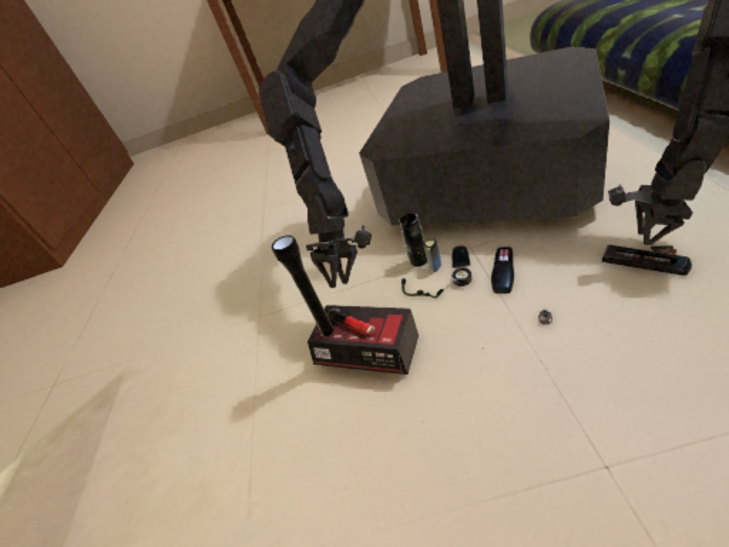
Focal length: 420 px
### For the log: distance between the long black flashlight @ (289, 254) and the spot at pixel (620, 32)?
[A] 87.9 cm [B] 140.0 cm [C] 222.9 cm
[B]

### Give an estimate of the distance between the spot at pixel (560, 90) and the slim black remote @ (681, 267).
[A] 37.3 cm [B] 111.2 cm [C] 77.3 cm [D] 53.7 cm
[D]

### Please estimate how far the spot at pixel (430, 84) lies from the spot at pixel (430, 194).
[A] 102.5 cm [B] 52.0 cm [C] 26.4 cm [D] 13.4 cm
[B]

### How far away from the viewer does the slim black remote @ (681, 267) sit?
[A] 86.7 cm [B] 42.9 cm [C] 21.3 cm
[A]

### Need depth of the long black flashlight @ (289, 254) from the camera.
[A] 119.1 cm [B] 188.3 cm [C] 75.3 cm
[C]

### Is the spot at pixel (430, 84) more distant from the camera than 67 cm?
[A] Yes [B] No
[A]

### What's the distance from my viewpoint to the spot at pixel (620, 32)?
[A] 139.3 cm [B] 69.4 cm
[A]

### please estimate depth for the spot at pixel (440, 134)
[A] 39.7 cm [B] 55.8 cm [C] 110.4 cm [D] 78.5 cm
[C]

